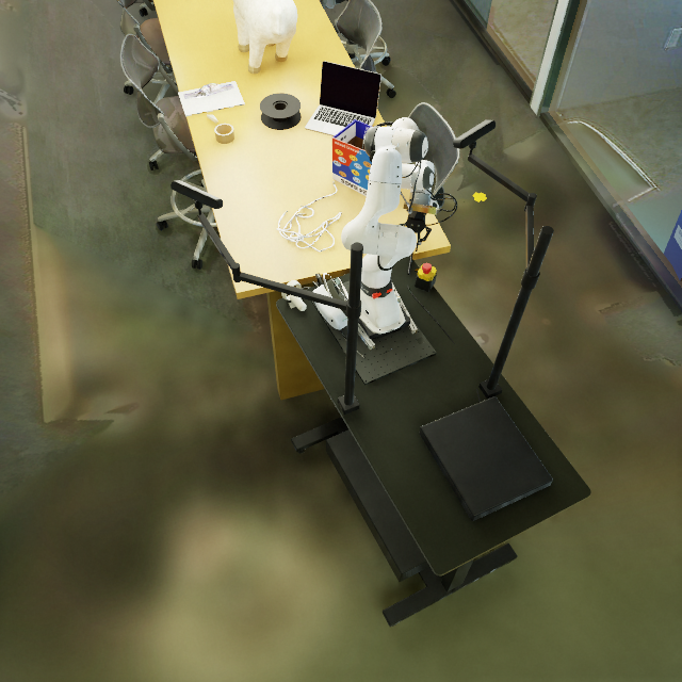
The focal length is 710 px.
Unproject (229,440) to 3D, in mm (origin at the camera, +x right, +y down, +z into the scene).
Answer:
(-554, 495, 3551)

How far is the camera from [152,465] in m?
3.467

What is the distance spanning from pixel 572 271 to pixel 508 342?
216.7 cm

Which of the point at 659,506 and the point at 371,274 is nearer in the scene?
the point at 371,274

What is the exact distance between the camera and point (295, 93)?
3606 mm

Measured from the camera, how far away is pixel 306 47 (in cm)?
384.5

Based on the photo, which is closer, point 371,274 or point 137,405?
point 371,274

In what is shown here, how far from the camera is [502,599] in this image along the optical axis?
311.2cm

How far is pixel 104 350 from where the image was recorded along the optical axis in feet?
12.676

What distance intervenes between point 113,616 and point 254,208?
1.853 m

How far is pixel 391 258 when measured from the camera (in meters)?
2.439

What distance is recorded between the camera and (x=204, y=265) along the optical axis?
13.880 feet

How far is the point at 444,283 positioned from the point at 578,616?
1.919 metres

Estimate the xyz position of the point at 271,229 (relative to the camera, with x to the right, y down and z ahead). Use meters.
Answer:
(-0.297, -0.474, 3.042)

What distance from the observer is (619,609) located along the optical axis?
309.5 centimetres

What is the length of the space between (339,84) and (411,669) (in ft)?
8.696

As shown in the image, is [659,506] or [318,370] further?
[659,506]
